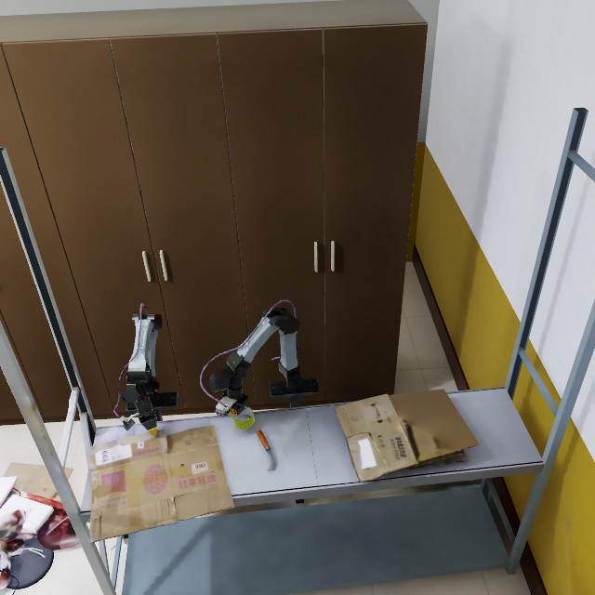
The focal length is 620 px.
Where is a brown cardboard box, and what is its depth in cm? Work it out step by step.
Position in the image: (144, 488)
Opposite edges: (91, 494), (223, 463)
Span in the image = √((223 − 91)² + (494 − 463)²) = 136 px
Real span ≈ 48.3 cm
Distance from the camera = focal length × real span / span in the image = 620 × 48.3 / 136 = 220.2 cm
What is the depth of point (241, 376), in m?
2.344
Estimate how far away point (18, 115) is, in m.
2.459
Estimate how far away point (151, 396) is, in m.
2.524
